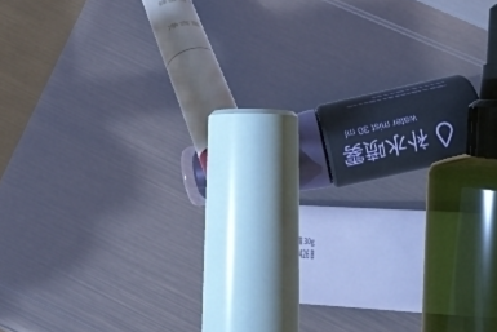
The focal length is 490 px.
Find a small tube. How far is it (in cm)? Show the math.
Position in the image: (168, 5)
Edge pixels: (168, 70), (214, 54)
Size in pixels = √((214 − 168)² + (70 − 54)²) = 49 px
Physical size ≈ 1.4 cm
Depth = focal length × physical size / size in pixels = 490 × 1.4 / 49 = 14.0 cm
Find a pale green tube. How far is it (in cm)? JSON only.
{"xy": [245, 234], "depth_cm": 7.0}
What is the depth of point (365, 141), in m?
0.141
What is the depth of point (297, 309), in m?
0.074
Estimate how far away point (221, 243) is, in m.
0.071
